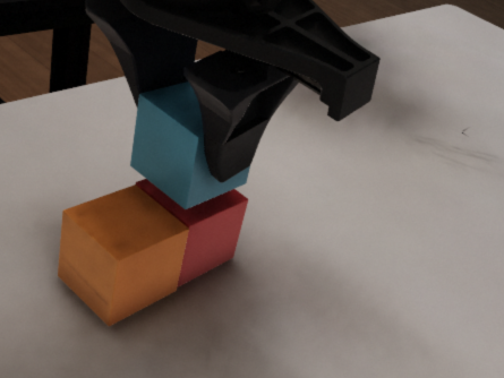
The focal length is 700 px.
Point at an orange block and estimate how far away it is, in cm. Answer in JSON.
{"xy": [126, 247], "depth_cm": 30.1}
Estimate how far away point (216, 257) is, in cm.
36.0
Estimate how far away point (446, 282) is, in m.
0.406
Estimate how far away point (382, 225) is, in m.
0.436
